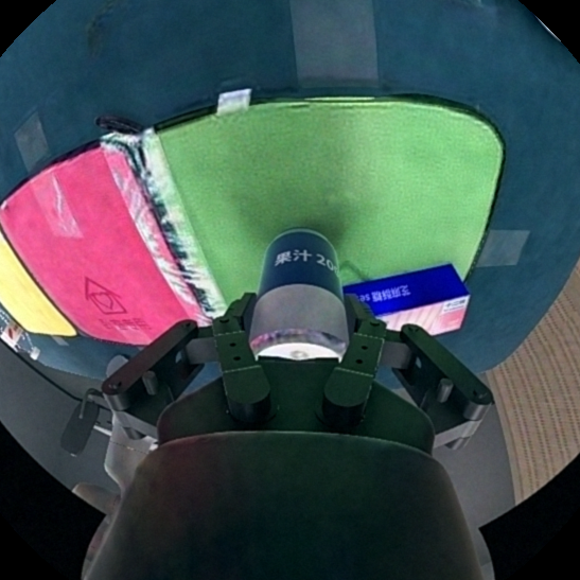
Question: How far from the camera would you say the pink mat near x=129, y=294 is? (in mm)
Answer: 262 mm

Question: Let me know the depth of point x=347, y=263. (in mm)
Answer: 223 mm

Question: how far away is the clear water bottle near x=14, y=330 from the camera in this shot
(in mm)
Answer: 348 mm

Question: Which of these is closer to the viewer: the yellow mat near x=40, y=315 or point x=368, y=214?
Answer: Point x=368, y=214

Question: Estimate the camera's range to point x=462, y=68. (in mm)
Answer: 95 mm

Question: whether point x=475, y=83 is farther from the viewer than point x=15, y=291
True or false?
Answer: False

Question: In the actual world, the yellow mat near x=40, y=315 is how far from the pink mat near x=129, y=294? (in mm)
Answer: 305 mm

Question: Out of point x=283, y=120 and point x=63, y=329, which is closer in?
Answer: Point x=283, y=120

